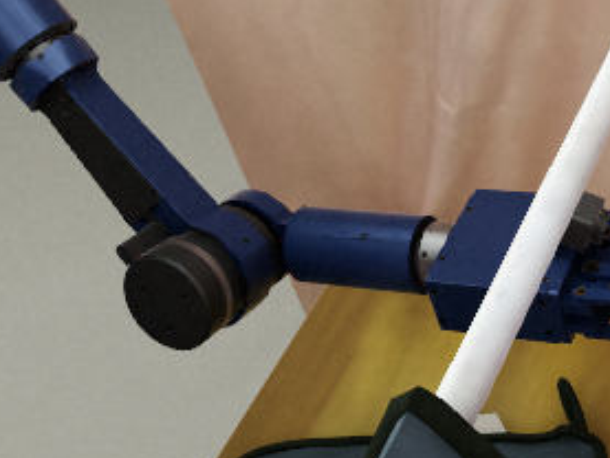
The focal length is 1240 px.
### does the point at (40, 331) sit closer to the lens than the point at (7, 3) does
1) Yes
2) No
2) No

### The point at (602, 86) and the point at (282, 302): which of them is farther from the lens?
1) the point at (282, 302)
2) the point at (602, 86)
1) the point at (282, 302)

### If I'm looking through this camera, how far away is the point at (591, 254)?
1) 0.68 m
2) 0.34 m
1) 0.68 m

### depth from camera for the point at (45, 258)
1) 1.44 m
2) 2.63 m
2) 2.63 m

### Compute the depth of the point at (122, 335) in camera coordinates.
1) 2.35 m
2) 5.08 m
1) 2.35 m

